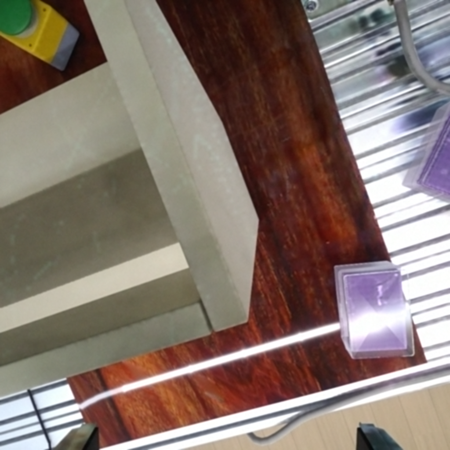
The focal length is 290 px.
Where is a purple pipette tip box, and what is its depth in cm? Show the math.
Pixel: (375, 324)
Edges: (370, 262), (379, 357)
Size in pixels = √((379 - 370)² + (357 - 262)²) = 95 px
Real size ≈ 13.3 cm
Depth = focal length × real size / size in pixels = 290 × 13.3 / 95 = 40.6 cm
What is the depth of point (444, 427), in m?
1.210
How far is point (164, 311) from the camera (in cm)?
10.0
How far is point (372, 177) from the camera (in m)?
0.458
